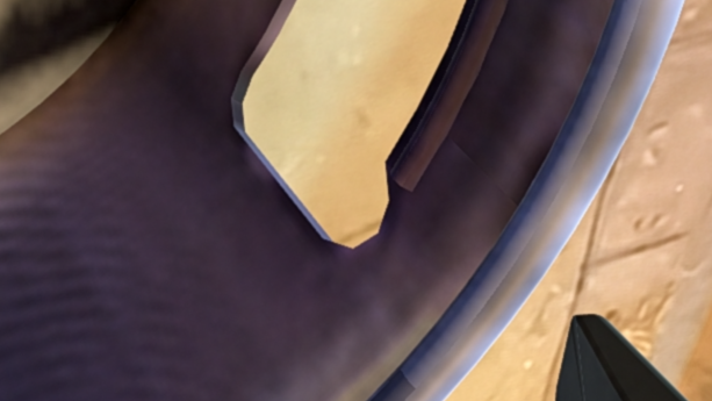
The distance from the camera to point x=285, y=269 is 197 millimeters.
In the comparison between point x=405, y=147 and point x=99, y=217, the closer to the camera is point x=405, y=147.
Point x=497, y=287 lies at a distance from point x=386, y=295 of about 22 millimeters.
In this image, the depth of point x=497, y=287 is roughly 168 millimeters.
